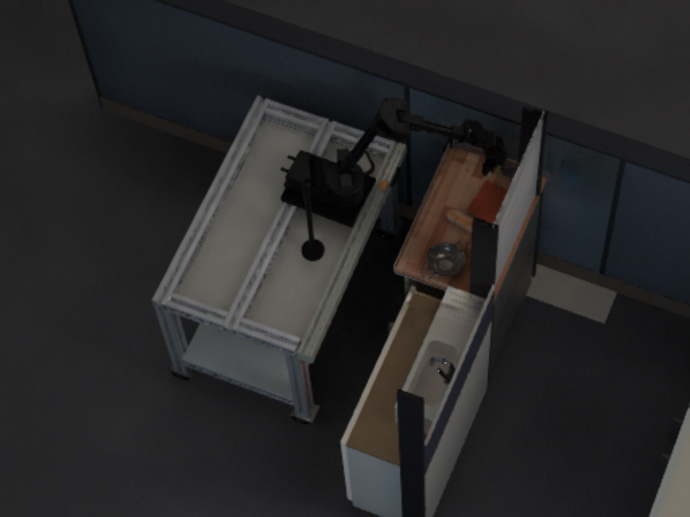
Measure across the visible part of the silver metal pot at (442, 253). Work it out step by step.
Physical span ≈ 9.8 cm
Edge pixels: (425, 261), (464, 261)
Span in pixels = 464 - 425 = 39 px
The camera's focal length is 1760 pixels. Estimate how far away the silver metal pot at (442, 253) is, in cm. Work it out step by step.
Distance from the camera = focal length × physical span / span in pixels = 1760 × 9.8 / 39 = 442.3 cm
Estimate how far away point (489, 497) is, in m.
4.701
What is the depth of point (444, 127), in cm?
428.2
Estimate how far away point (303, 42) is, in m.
4.523
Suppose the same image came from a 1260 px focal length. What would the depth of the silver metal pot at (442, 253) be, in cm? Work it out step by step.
Distance from the camera = focal length × physical span / span in pixels = 1260 × 9.8 / 39 = 316.6 cm
